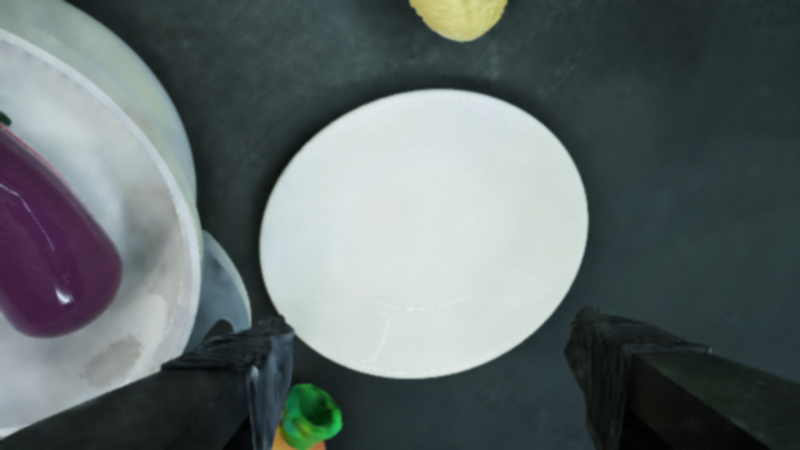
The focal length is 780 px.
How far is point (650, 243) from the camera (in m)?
0.26
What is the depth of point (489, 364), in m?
0.28
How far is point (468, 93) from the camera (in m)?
0.22
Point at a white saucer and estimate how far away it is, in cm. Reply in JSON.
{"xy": [438, 234], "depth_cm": 24.6}
